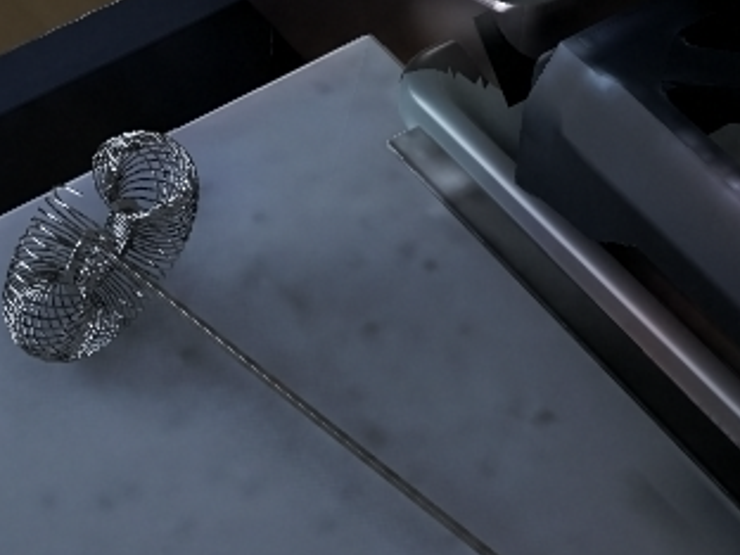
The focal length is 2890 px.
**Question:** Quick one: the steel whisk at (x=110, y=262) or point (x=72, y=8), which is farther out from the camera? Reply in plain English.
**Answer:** In terms of distance to the camera, between point (x=72, y=8) and the steel whisk at (x=110, y=262) the larger belongs to point (x=72, y=8).

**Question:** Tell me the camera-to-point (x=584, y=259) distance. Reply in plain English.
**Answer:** Along the camera's viewing axis, point (x=584, y=259) is 21.1 inches out.

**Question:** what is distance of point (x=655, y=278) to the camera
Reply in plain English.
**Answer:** The range from the camera to point (x=655, y=278) is 21.2 inches.

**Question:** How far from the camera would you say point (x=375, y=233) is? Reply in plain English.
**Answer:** From the viewpoint of this photo, point (x=375, y=233) is 21.7 inches away.

